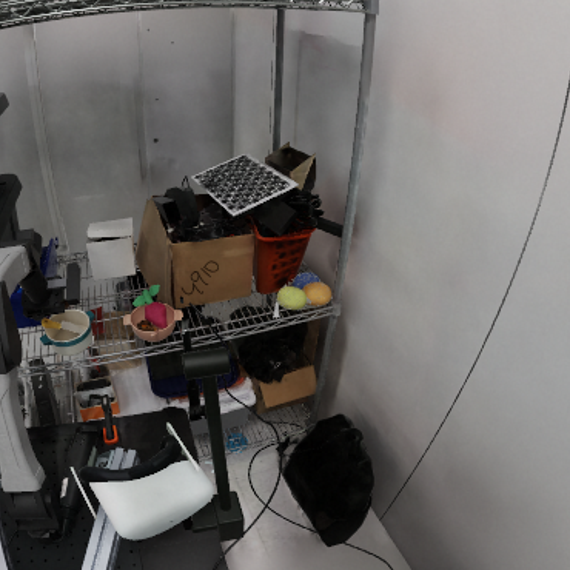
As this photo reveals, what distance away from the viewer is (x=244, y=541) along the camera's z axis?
1290 mm

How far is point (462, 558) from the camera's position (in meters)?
0.961

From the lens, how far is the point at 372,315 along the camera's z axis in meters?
1.211

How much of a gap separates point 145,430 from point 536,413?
0.780 m

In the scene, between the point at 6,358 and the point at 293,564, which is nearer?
the point at 6,358

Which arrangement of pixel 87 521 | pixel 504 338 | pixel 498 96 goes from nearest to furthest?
pixel 87 521 → pixel 498 96 → pixel 504 338

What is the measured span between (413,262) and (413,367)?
283 mm

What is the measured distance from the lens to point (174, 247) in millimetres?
1039

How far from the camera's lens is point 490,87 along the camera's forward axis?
2.144 ft

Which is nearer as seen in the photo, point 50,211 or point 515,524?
point 515,524

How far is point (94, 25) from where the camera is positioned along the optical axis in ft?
4.493

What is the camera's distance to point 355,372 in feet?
4.485

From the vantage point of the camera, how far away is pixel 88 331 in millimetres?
978

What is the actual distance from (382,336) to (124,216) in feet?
4.553

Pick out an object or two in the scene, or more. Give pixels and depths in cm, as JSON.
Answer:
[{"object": "white cardboard box", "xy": [116, 244], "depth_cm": 118.7}, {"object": "checkered calibration board", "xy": [241, 184], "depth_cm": 113.9}]

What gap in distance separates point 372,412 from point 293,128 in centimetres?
98.4

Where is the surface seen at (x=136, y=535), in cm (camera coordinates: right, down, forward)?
(-20.2, 36.4, 50.8)

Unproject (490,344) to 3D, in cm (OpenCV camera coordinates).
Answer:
(43.0, 12.9, 81.1)
